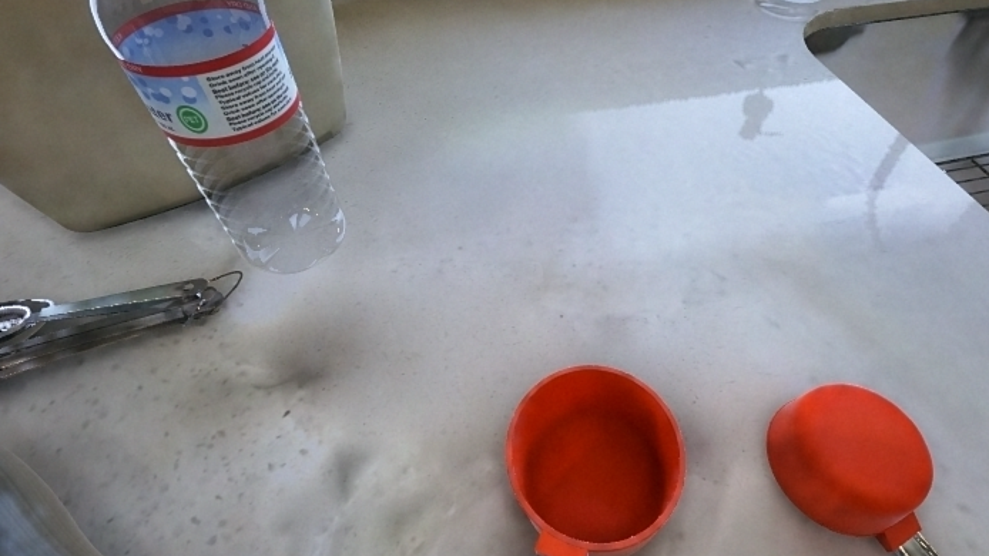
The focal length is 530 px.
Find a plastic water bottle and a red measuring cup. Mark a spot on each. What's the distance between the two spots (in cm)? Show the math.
Plastic water bottle: pixel (240, 94), depth: about 23.2 cm
Red measuring cup: pixel (569, 445), depth: about 24.7 cm
Offset across the image: about 21.6 cm
Depth offset = 24.7 - 23.2 = 1.5 cm
Straight-line distance = sqrt(offset across the image^2 + depth offset^2) = sqrt(21.6^2 + 1.5^2) = 21.7 cm
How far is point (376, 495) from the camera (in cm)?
23.6
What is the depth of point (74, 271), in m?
0.322
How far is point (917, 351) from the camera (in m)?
0.286
